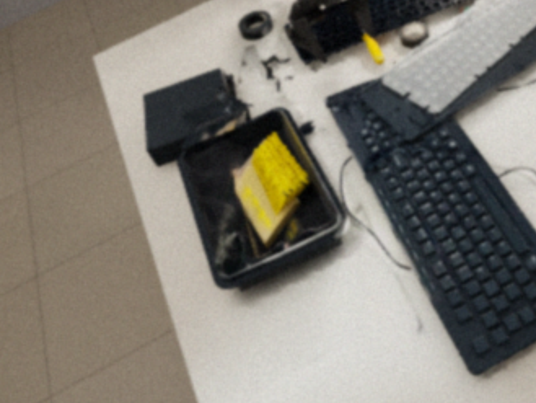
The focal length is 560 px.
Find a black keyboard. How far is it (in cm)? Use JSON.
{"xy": [517, 286], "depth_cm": 63.2}
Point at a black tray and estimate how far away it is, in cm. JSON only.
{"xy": [210, 193], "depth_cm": 79.2}
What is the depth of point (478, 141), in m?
0.791
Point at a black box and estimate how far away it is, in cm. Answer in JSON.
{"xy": [168, 128], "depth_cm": 90.0}
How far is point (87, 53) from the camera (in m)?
2.534
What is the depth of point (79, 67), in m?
2.474
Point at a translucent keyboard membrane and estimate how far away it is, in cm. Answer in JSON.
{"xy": [442, 84], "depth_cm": 84.5}
